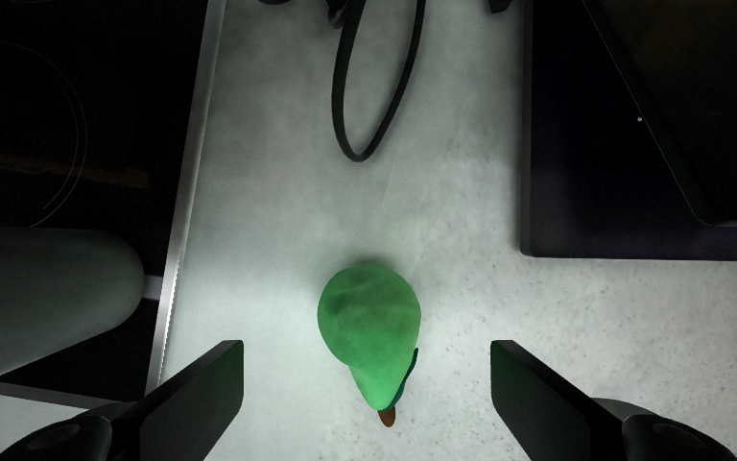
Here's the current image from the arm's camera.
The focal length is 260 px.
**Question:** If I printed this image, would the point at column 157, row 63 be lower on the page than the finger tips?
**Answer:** no

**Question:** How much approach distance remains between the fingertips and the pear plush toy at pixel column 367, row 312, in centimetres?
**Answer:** roughly 3.0 centimetres

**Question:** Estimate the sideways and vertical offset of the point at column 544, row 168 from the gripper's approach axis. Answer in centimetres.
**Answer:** right: 11.8 centimetres, up: 8.9 centimetres

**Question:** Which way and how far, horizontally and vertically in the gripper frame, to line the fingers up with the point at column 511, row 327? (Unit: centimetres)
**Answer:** right: 10.5 centimetres, down: 2.2 centimetres

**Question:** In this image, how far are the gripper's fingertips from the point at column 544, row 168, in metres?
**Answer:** roughly 0.167 metres

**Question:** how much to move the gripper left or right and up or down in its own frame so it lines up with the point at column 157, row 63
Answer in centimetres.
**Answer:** left: 15.2 centimetres, up: 16.8 centimetres

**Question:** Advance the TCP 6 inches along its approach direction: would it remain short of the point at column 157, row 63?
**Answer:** no

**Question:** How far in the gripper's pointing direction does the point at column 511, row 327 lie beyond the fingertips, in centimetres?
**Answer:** roughly 9.5 centimetres

